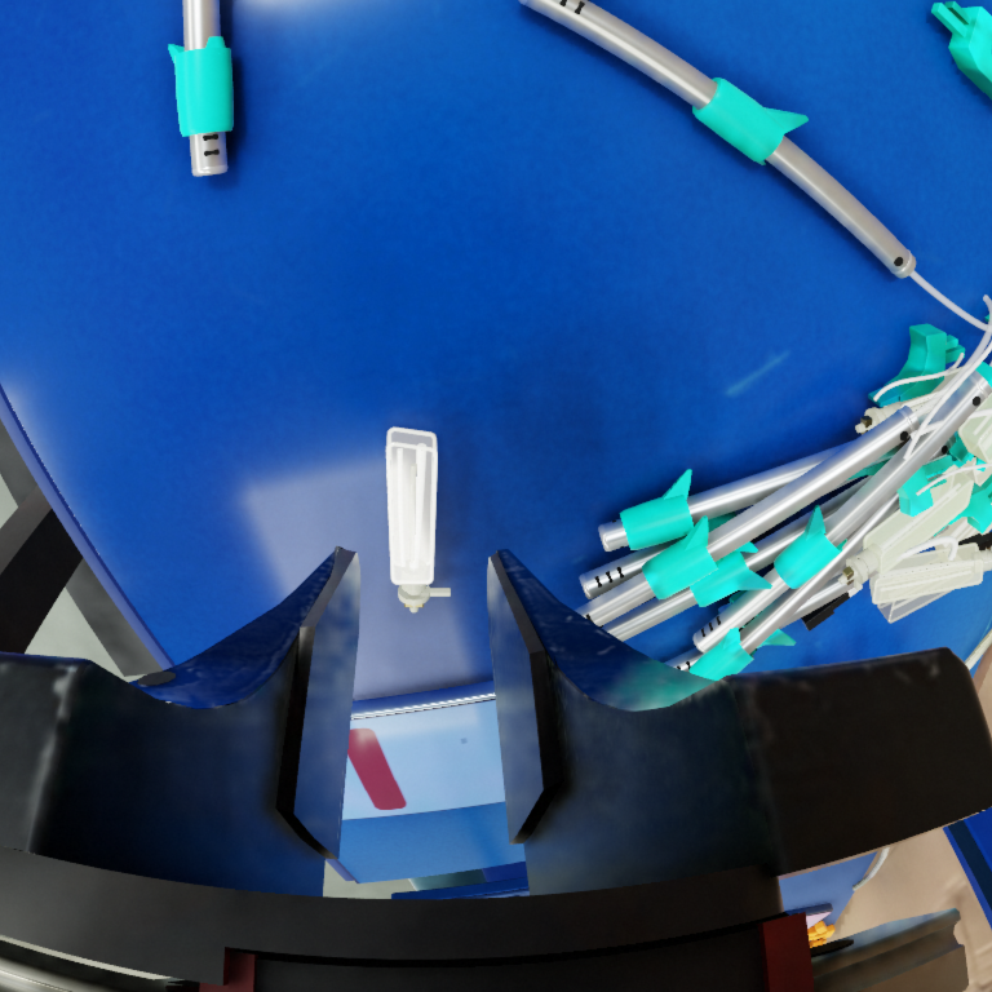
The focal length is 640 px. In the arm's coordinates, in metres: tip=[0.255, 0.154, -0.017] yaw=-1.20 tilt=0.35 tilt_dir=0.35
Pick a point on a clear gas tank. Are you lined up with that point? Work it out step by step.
Clear gas tank: at (404, 508)
Spot straight below the gripper: (419, 465)
Gap right in the image: about -0.005 m
Gap up in the image: about -0.014 m
Image right, in the arm's axes = (cos(yaw), sin(yaw)) = (cos(-1.20), sin(-1.20)) = (0.362, -0.932)
Image up, in the arm's axes = (-sin(yaw), cos(yaw)) = (0.932, 0.362)
Move = gap right * image right + gap up * image up = -0.005 * (0.362, -0.932) + (-0.014) * (0.932, 0.362) = (-0.015, 0.000) m
Target = tip + move = (0.255, 0.154) + (-0.015, 0.000) = (0.240, 0.154) m
Length of the move = sqrt((-0.015)^2 + 0.000^2) = 0.015 m
Lined up (within 0.02 m)? 0.015 < 0.02, so yes
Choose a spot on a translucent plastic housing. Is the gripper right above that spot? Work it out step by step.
Translucent plastic housing: at (884, 588)
Spot straight below the gripper: (419, 465)
Gap right in the image: about 0.178 m
Gap up in the image: about -0.052 m
Image right, in the arm's axes = (cos(yaw), sin(yaw)) = (cos(-1.20), sin(-1.20)) = (0.362, -0.932)
Image up, in the arm's axes = (-sin(yaw), cos(yaw)) = (0.932, 0.362)
Move = gap right * image right + gap up * image up = 0.178 * (0.362, -0.932) + (-0.052) * (0.932, 0.362) = (0.016, -0.185) m
Target = tip + move = (0.255, 0.154) + (0.016, -0.185) = (0.271, -0.031) m
Length of the move = sqrt(0.016^2 + (-0.185)^2) = 0.186 m
Lined up (within 0.02 m)? 0.186 >= 0.02, so no
